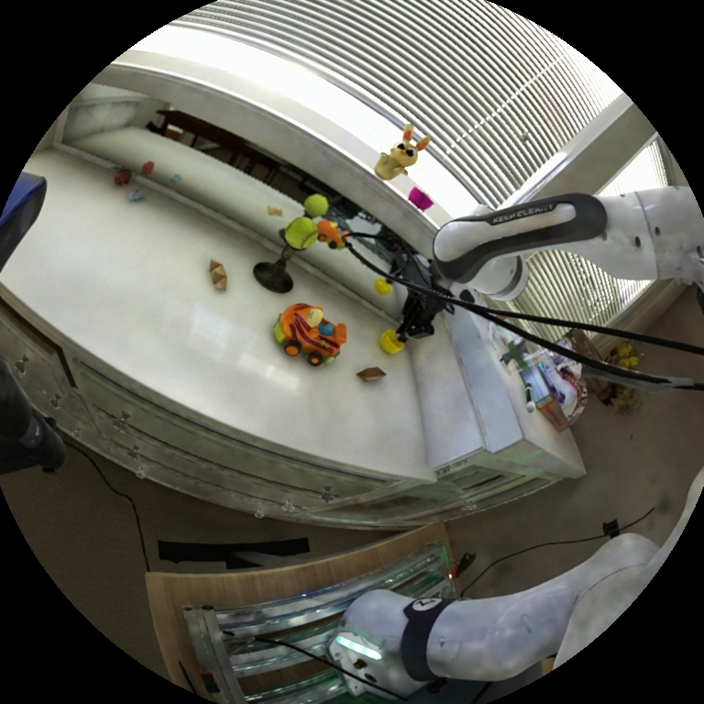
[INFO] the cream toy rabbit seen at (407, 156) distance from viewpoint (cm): 38.4
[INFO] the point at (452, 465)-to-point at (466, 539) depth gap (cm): 70.9
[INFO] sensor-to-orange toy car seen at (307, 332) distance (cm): 40.6
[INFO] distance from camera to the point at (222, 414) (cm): 29.2
